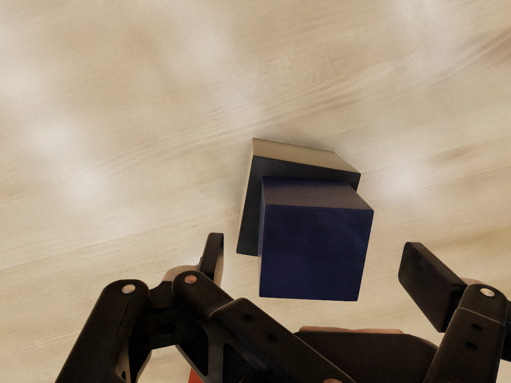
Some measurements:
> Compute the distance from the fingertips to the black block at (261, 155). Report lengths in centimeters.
5.8 cm
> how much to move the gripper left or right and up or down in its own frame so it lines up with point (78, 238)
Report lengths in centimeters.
left 18.0 cm / down 4.9 cm
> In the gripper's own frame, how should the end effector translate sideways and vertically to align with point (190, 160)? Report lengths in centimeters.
left 7.9 cm / up 2.0 cm
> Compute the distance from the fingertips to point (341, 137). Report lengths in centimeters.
11.7 cm
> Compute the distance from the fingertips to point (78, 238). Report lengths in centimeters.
21.3 cm
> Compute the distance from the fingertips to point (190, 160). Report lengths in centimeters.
13.1 cm
